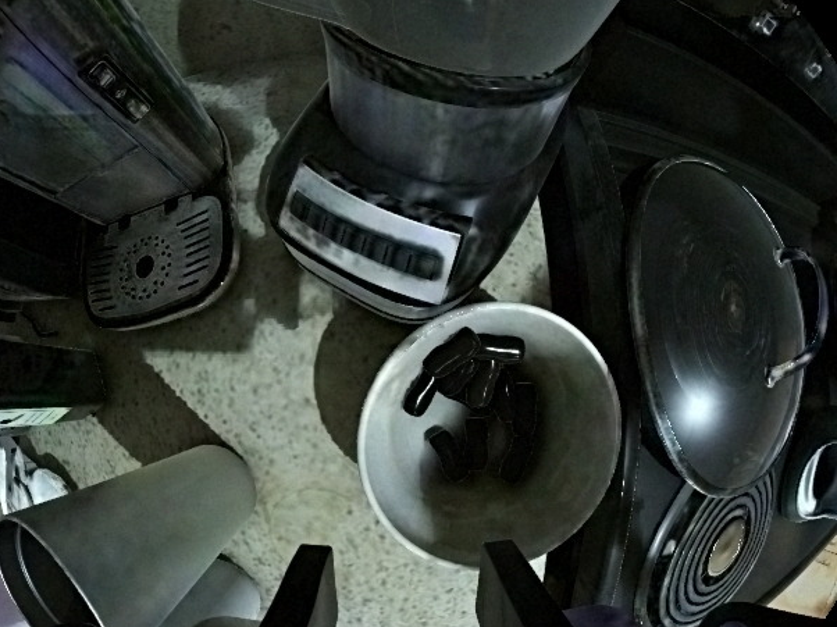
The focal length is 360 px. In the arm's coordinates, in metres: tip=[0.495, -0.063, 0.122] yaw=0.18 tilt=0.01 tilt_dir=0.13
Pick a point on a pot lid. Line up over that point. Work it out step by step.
Pot lid: at (732, 403)
Going straight down, the gripper lands at: (394, 440)
Offset right in the image ≈ 0.241 m
Offset up in the image ≈ 0.015 m
Image right, in the arm's axes = (cos(yaw), sin(yaw)) = (cos(0.18), sin(0.18)) = (0.984, 0.179)
Image up, in the arm's axes = (-sin(yaw), cos(yaw)) = (-0.179, 0.984)
Move = offset right · image right + offset up · image up = 0.241 · (0.984, 0.179) + 0.015 · (-0.179, 0.984) = (0.234, 0.058) m
Goal = tip + move = (0.495, -0.063) + (0.234, 0.058) = (0.729, -0.005) m
Length of the move = √(0.234² + 0.058²) = 0.241 m
Already lined up (within 0.02 m)? 0.241 ≥ 0.02, so no
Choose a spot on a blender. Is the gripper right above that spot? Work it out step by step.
Blender: at (364, 220)
Going straight down, the gripper lands at: (394, 440)
Offset right in the image ≈ -0.016 m
Offset up in the image ≈ 0.123 m
Image right, in the arm's axes = (cos(yaw), sin(yaw)) = (cos(0.18), sin(0.18)) = (0.984, 0.179)
Image up, in the arm's axes = (-sin(yaw), cos(yaw)) = (-0.179, 0.984)
Move = offset right · image right + offset up · image up = -0.016 · (0.984, 0.179) + 0.123 · (-0.179, 0.984) = (-0.038, 0.118) m
Goal = tip + move = (0.495, -0.063) + (-0.038, 0.118) = (0.457, 0.055) m
Length of the move = √((-0.038)² + 0.118²) = 0.124 m
Lined up (within 0.02 m)? 0.124 ≥ 0.02, so no
